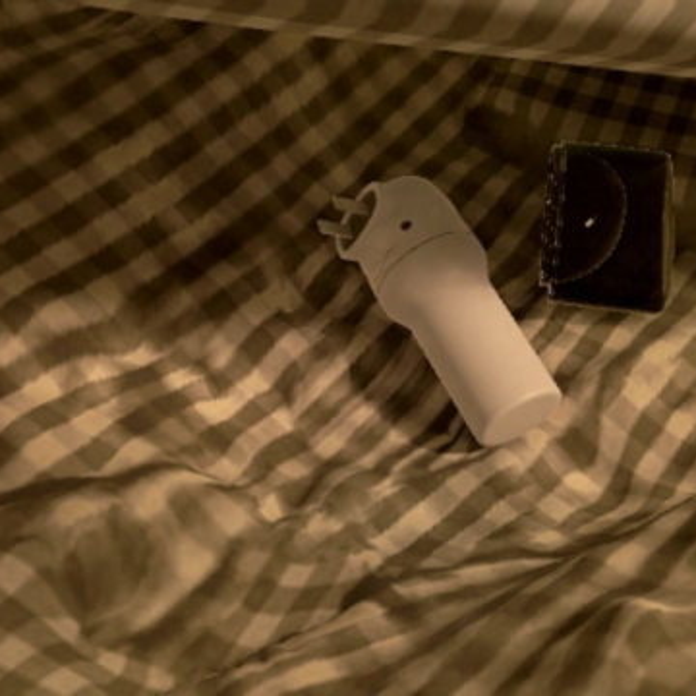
The real width of the glossy black case at (x=613, y=256) is roughly 50 mm.
The glossy black case at (x=613, y=256) lies at roughly 422 mm from the camera.
